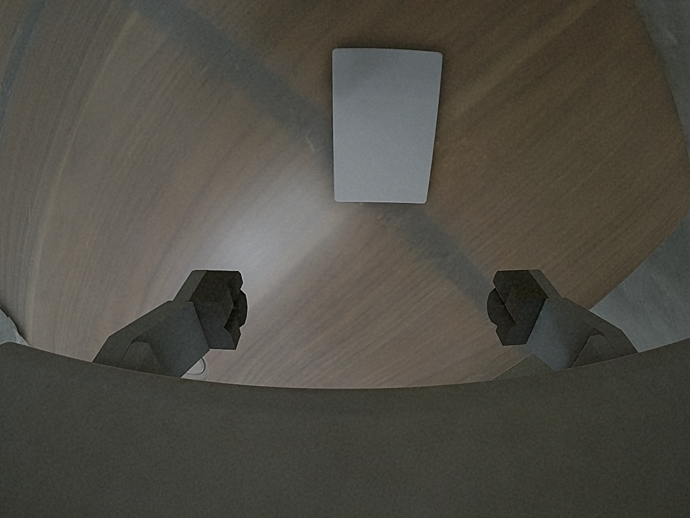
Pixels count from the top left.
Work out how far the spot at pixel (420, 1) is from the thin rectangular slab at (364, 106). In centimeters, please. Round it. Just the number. 7
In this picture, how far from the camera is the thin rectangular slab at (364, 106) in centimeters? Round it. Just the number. 15
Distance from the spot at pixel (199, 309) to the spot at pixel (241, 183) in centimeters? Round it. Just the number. 11
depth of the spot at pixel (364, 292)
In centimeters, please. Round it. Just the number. 22
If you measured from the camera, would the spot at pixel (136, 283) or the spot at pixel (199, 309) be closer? spot at pixel (199, 309)
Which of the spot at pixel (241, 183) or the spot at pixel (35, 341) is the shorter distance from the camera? spot at pixel (241, 183)
